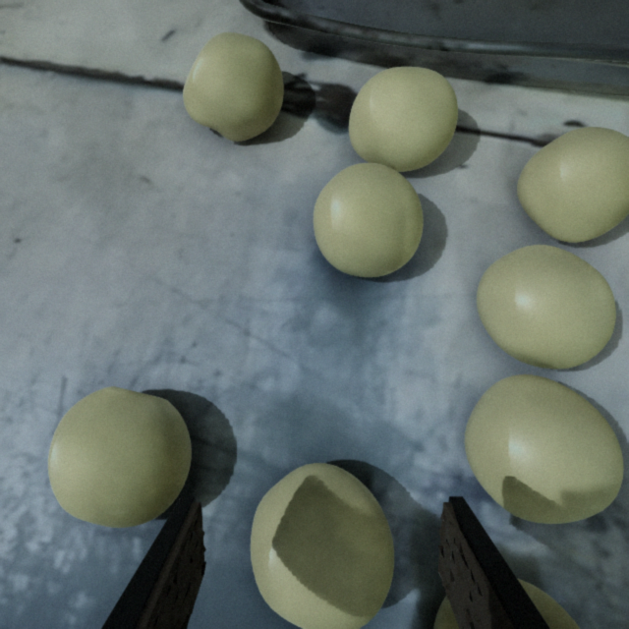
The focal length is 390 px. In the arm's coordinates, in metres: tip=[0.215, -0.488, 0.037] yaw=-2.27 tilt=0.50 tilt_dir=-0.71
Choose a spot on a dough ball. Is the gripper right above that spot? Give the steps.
Dough ball: pixel (359, 220)
Where the gripper would land: (319, 516)
Offset right in the picture: about 0.019 m
Offset up in the picture: about 0.126 m
Picture right, in the arm's axes = (cos(yaw), sin(yaw)) = (cos(-2.27), sin(-2.27)) = (-0.644, -0.765)
Picture up, in the arm's axes = (-sin(yaw), cos(yaw)) = (0.765, -0.644)
Move = offset right * picture right + offset up * picture up = 0.019 * (-0.644, -0.765) + 0.126 * (0.765, -0.644) = (0.084, -0.096) m
Goal = tip + move = (0.215, -0.488) + (0.084, -0.096) = (0.299, -0.584) m
Distance to move = sqrt(0.084^2 + (-0.096)^2) = 0.128 m
Lined up (within 0.02 m)? 0.128 >= 0.02, so no
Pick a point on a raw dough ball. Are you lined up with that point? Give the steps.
Raw dough ball: pixel (416, 122)
Where the gripper would land: (319, 516)
Offset right in the picture: about 0.051 m
Offset up in the picture: about 0.187 m
Picture right, in the arm's axes = (cos(yaw), sin(yaw)) = (cos(-2.27), sin(-2.27)) = (-0.644, -0.765)
Picture up, in the arm's axes = (-sin(yaw), cos(yaw)) = (0.765, -0.644)
Move = offset right * picture right + offset up * picture up = 0.051 * (-0.644, -0.765) + 0.187 * (0.765, -0.644) = (0.110, -0.159) m
Goal = tip + move = (0.215, -0.488) + (0.110, -0.159) = (0.325, -0.647) m
Distance to move = sqrt(0.110^2 + (-0.159)^2) = 0.193 m
Lined up (within 0.02 m)? 0.193 >= 0.02, so no
